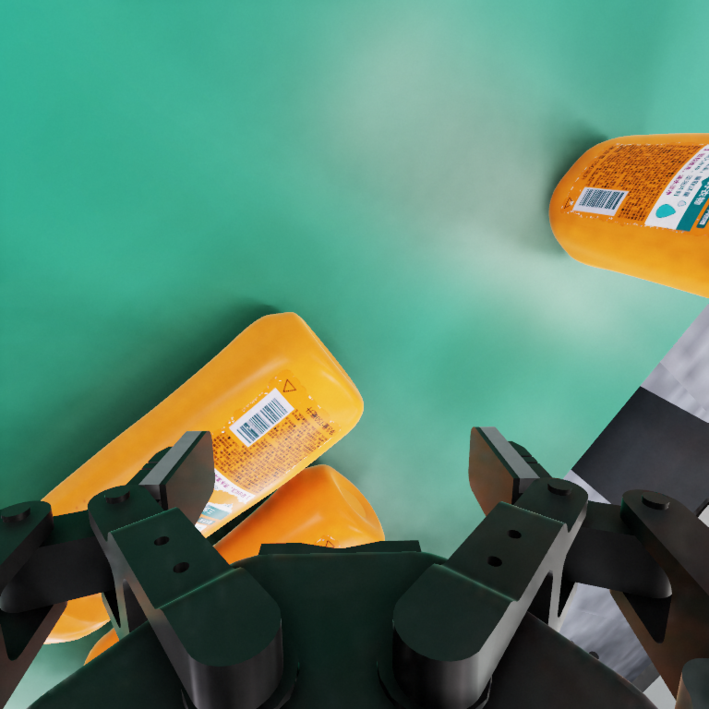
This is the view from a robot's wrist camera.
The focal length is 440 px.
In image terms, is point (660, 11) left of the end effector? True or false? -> False.
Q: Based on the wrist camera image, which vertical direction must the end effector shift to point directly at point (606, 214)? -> Up.
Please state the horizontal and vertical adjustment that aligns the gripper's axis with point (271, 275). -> Left: 44 mm, up: 53 mm.
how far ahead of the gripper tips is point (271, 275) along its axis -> Roughly 138 mm.
